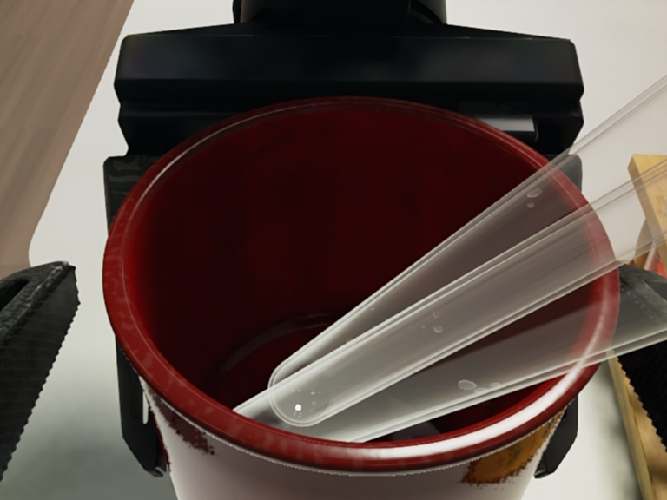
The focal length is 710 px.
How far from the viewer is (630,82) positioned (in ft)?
1.761

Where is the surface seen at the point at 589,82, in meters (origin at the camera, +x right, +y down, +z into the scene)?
(0.192, -0.126, 0.537)

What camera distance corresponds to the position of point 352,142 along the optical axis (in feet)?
0.482

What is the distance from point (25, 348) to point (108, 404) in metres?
0.242

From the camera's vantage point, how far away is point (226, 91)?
0.161m

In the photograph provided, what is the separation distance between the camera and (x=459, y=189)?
146mm

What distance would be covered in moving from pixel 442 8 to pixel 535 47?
0.031 meters

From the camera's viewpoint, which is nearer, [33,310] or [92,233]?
[33,310]

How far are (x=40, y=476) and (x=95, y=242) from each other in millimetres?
145

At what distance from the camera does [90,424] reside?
0.325 meters

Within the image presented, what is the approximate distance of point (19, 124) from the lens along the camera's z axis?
5.825 feet

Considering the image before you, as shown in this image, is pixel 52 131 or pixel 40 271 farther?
pixel 52 131

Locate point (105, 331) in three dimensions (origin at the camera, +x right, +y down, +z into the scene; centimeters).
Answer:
(-11.7, 4.2, 36.3)

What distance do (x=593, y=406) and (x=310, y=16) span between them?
251 millimetres

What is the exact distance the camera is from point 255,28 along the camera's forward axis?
0.165 metres

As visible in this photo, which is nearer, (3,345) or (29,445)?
(3,345)

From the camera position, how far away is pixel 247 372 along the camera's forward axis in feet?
0.582
